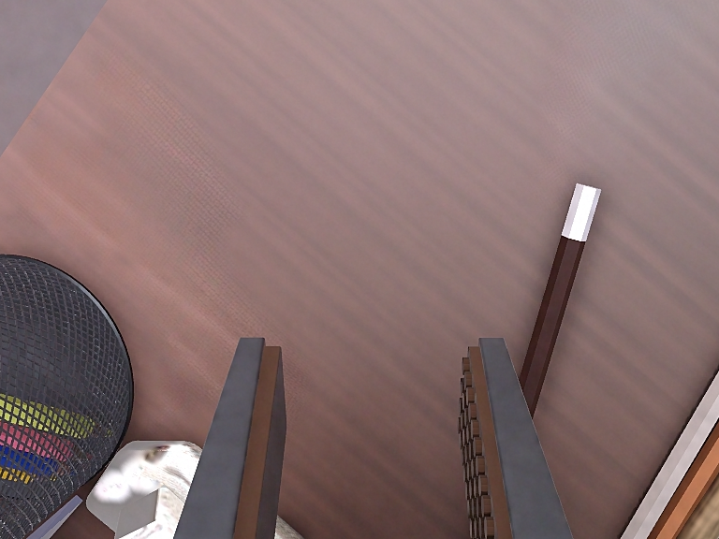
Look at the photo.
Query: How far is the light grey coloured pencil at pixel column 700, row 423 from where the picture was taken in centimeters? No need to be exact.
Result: approximately 26 cm
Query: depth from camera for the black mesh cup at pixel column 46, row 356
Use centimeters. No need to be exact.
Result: approximately 30 cm
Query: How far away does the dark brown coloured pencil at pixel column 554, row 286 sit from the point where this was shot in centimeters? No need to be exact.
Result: approximately 26 cm
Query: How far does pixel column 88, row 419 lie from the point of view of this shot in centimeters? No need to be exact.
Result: approximately 26 cm
